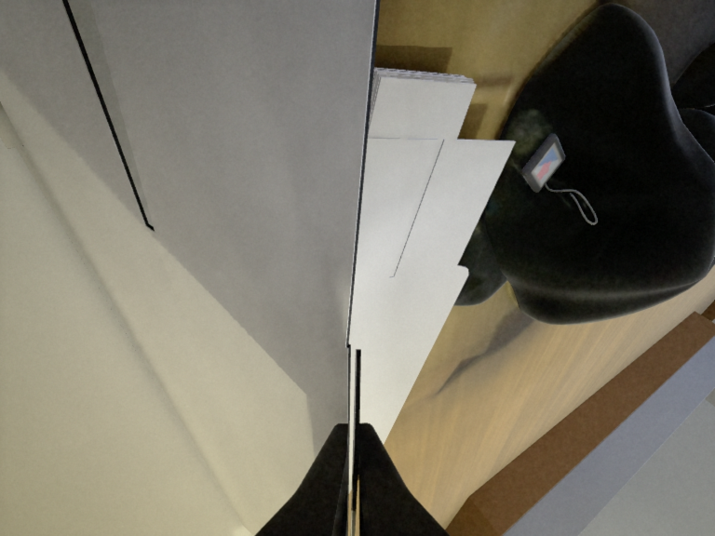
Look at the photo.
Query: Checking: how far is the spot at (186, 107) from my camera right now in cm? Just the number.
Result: 7.9
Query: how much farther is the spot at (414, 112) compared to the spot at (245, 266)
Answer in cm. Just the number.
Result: 13.3
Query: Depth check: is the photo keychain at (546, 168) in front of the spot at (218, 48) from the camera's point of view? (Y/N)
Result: N.
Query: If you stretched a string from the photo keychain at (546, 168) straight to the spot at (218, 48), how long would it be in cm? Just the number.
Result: 31.2
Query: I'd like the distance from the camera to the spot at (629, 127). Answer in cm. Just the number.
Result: 31.3
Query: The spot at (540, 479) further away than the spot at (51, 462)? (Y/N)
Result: Y.
